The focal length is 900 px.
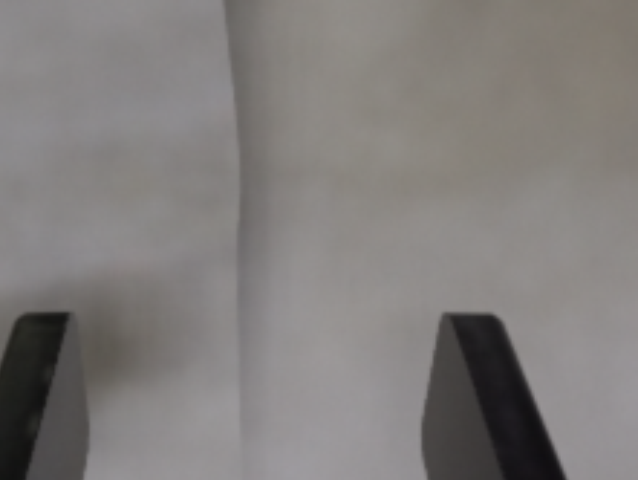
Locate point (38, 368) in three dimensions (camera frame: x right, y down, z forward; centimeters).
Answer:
(-2.9, 1.3, 9.0)

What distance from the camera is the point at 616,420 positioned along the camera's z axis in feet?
0.522

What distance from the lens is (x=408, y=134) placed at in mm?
125

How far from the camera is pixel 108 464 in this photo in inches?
5.87

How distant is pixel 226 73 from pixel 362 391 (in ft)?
0.243

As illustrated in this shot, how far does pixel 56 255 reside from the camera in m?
0.119

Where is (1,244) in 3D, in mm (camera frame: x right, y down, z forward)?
(-42, 1, 116)

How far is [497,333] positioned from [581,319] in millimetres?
52

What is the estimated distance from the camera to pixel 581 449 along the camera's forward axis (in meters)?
0.162

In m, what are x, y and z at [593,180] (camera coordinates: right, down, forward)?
(0.038, -0.008, 0.132)

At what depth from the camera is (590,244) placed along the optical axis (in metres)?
0.138

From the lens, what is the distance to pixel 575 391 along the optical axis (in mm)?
154

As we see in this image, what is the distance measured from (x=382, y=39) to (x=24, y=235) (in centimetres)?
5.3

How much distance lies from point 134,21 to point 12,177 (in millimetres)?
28

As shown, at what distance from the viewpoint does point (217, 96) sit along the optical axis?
0.093m

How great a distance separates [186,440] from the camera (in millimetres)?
146

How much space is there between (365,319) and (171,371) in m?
0.031
